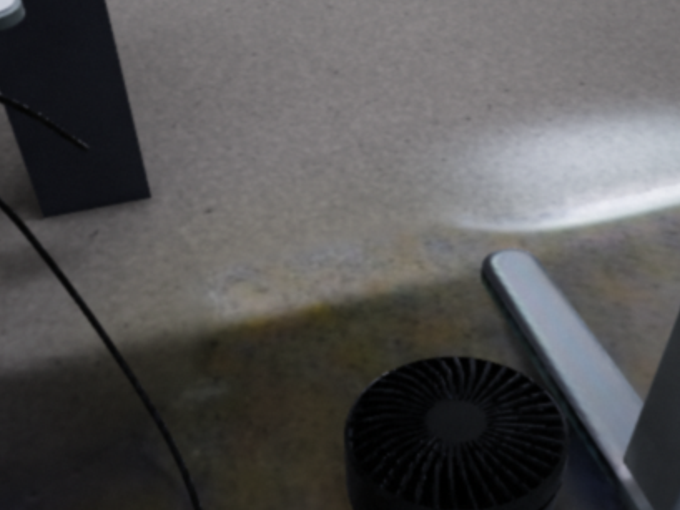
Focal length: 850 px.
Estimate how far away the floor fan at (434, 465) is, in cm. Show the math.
Actual size ≈ 19.6 cm
Opposite edges: (345, 465), (566, 465)
Size in pixels = 566 - 345 = 221 px
Depth = focal length * actual size / size in pixels = 850 * 19.6 / 221 = 75.4 cm
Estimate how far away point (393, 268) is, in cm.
105.5
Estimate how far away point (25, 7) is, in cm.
92.5
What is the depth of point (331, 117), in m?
1.281
